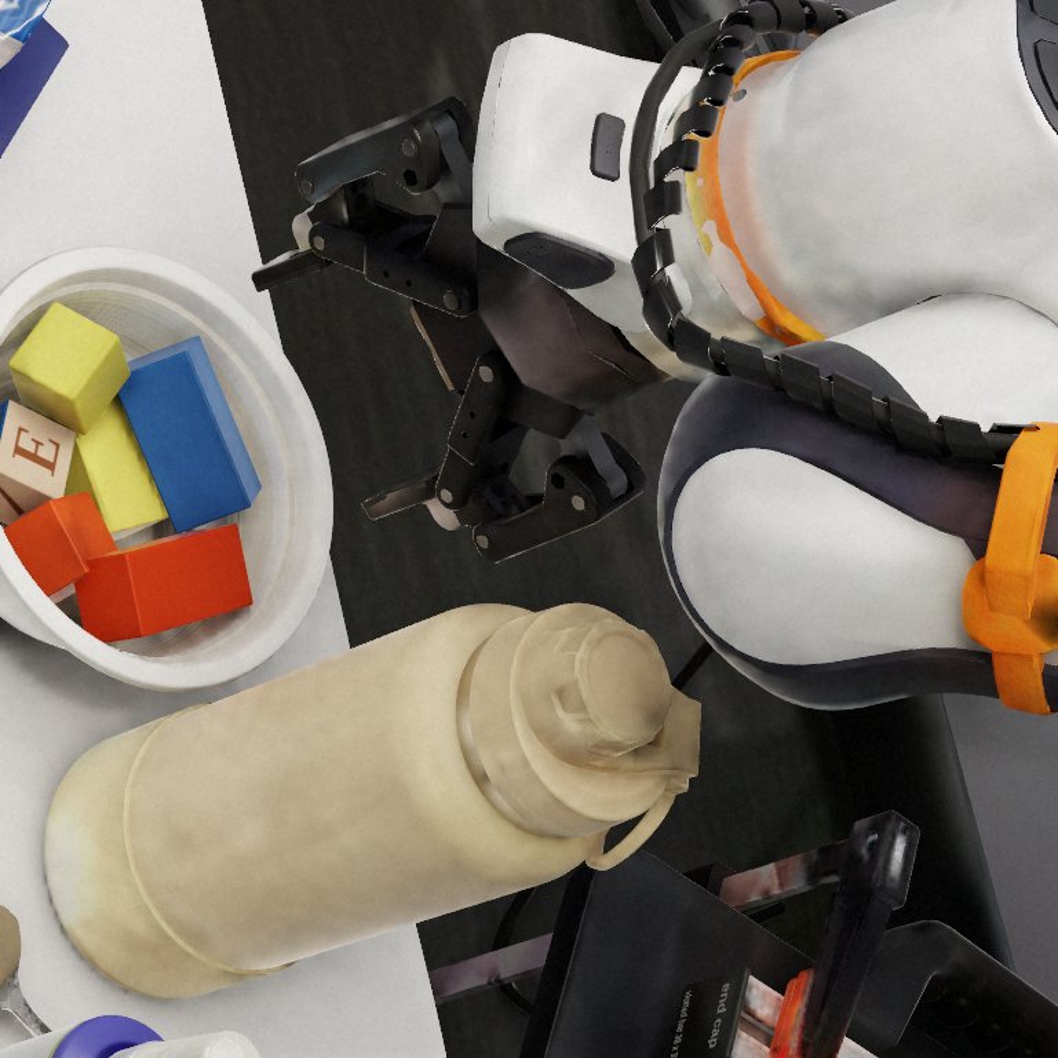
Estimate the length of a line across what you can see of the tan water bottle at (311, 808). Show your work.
Real size ≈ 8.9 cm
Edges: (267, 682), (357, 940)
Size in the image = sqrt((357 - 267)^2 + (940 - 682)^2) = 273 px
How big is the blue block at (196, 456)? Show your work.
Real size ≈ 6.3 cm
Edges: (153, 351), (221, 517)
Size in the image = sqrt((221 - 153)^2 + (517 - 351)^2) = 179 px
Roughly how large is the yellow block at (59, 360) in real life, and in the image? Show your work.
Real size ≈ 3.7 cm
Edges: (27, 337), (111, 399)
Size in the image = sqrt((111 - 27)^2 + (399 - 337)^2) = 104 px
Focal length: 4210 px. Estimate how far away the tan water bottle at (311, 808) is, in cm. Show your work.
Distance from the camera = focal length * real size / size in the image = 4210 * 8.9 / 273 = 137.2 cm
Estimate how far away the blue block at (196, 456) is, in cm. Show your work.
Distance from the camera = focal length * real size / size in the image = 4210 * 6.3 / 179 = 148.2 cm
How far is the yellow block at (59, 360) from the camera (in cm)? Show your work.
Distance from the camera = focal length * real size / size in the image = 4210 * 3.7 / 104 = 149.8 cm
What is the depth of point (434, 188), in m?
1.335
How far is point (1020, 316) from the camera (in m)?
1.181
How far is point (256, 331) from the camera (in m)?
1.476
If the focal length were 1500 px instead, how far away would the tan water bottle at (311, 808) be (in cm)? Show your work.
Distance from the camera = focal length * real size / size in the image = 1500 * 8.9 / 273 = 48.9 cm
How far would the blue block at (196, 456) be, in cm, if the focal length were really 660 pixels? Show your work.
Distance from the camera = focal length * real size / size in the image = 660 * 6.3 / 179 = 23.2 cm
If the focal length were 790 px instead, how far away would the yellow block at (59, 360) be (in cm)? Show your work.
Distance from the camera = focal length * real size / size in the image = 790 * 3.7 / 104 = 28.1 cm
